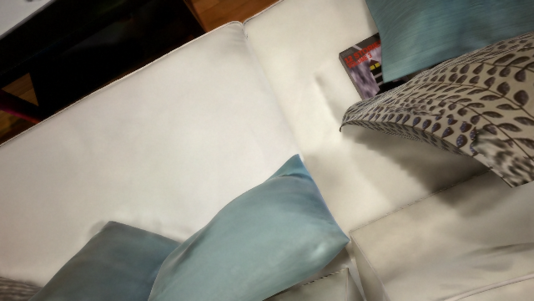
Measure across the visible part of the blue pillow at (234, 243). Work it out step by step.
True span ~ 16.0 cm
Edges: (214, 215), (272, 295)
Span in pixels = sqrt((272 - 214)**2 + (295 - 215)**2) = 99 px
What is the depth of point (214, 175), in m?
0.869
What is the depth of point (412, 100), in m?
0.545
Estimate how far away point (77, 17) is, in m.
1.190
